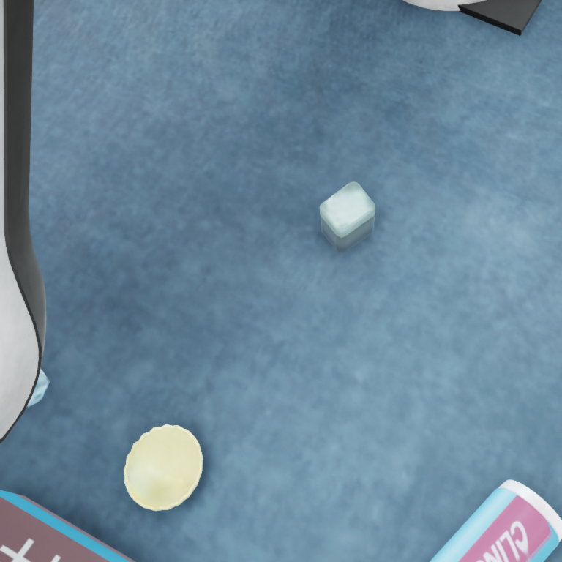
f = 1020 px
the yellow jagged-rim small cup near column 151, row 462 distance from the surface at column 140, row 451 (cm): 1.1
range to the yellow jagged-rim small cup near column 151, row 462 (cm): 60.8
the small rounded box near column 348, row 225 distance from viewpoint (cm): 63.8
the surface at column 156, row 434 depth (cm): 60.2
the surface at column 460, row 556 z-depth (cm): 53.9
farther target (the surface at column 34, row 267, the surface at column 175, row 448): surface at column 175, row 448
